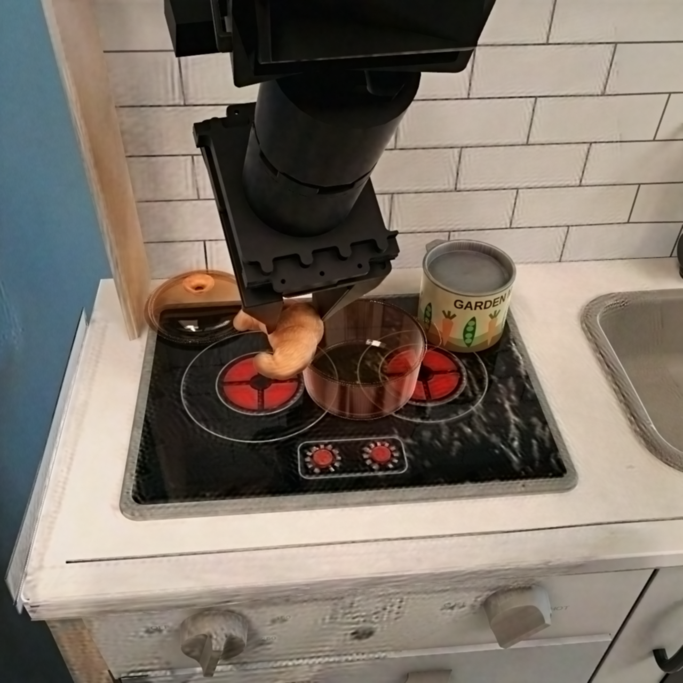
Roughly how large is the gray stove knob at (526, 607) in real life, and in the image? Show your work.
Real size ≈ 4.0 cm
Edge pixels: (489, 625), (548, 597)
Apparent size = sqrt((548 - 489)^2 + (625 - 597)^2) = 65 px
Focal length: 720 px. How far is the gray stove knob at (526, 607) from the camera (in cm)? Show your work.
Distance from the camera = focal length * real size / apparent size = 720 * 4.0 / 65 = 44.3 cm
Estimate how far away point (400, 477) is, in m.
0.445
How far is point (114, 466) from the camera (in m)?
0.453
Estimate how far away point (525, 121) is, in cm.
52.6
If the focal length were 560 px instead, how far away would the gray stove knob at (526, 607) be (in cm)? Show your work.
Distance from the camera = focal length * real size / apparent size = 560 * 4.0 / 65 = 34.5 cm
